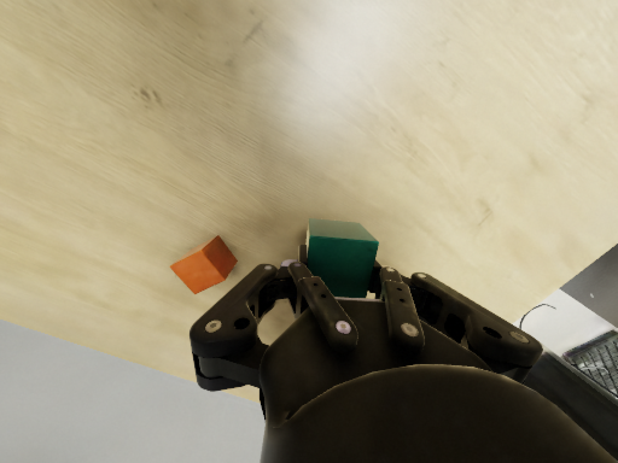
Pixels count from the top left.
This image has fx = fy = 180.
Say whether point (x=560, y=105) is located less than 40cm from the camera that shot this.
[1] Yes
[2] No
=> [1] Yes
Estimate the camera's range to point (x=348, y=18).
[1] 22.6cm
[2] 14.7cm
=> [2] 14.7cm
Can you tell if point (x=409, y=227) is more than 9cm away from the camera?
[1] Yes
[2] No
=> [1] Yes
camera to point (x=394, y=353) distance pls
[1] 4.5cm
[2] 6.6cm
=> [2] 6.6cm
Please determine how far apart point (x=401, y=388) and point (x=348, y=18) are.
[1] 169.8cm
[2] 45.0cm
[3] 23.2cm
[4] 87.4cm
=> [3] 23.2cm
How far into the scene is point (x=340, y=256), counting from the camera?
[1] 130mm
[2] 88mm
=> [1] 130mm
